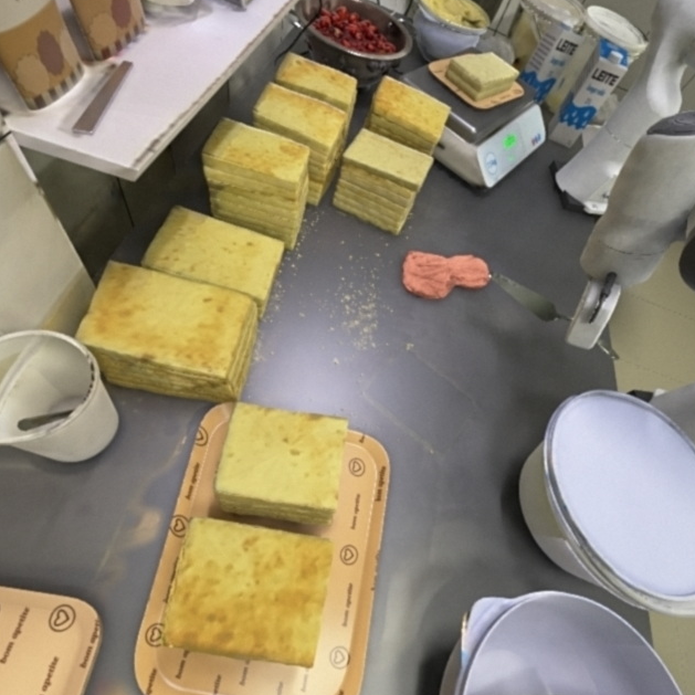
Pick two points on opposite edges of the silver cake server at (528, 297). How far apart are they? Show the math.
True size ~ 13.5 cm
Edges: (490, 271), (558, 319)
Size in pixels = sqrt((558 - 490)**2 + (319 - 271)**2) = 83 px
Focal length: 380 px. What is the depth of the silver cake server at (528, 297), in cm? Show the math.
Depth = focal length * true size / size in pixels = 380 * 13.5 / 83 = 61.8 cm
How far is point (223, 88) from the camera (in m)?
0.816
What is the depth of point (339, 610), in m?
0.441
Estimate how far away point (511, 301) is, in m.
0.756
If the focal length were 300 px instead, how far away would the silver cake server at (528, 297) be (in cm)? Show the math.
Depth = focal length * true size / size in pixels = 300 * 13.5 / 83 = 48.8 cm
